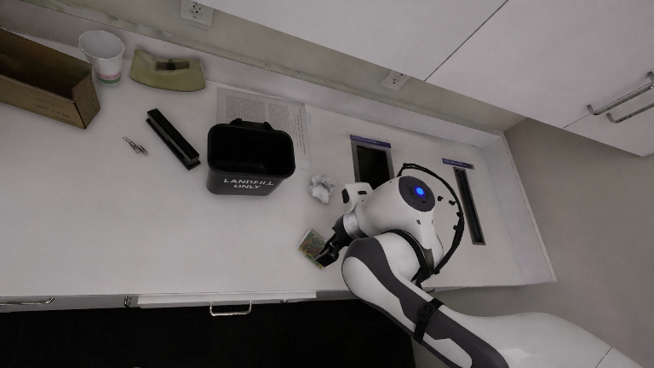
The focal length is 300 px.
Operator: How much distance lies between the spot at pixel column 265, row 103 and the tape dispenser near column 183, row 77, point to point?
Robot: 238 mm.
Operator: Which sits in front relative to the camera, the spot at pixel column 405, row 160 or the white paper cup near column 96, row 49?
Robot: The white paper cup near column 96, row 49.
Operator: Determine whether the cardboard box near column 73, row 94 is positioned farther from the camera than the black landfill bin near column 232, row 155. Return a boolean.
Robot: False
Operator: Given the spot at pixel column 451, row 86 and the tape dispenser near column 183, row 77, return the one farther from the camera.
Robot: The tape dispenser near column 183, row 77.
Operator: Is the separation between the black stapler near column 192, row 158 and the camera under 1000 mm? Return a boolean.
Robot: True
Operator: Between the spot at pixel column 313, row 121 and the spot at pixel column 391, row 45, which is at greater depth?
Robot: The spot at pixel column 313, row 121.
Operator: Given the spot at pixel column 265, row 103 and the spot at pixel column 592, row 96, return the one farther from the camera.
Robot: The spot at pixel column 265, row 103.
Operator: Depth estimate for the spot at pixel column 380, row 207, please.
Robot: 513 mm.
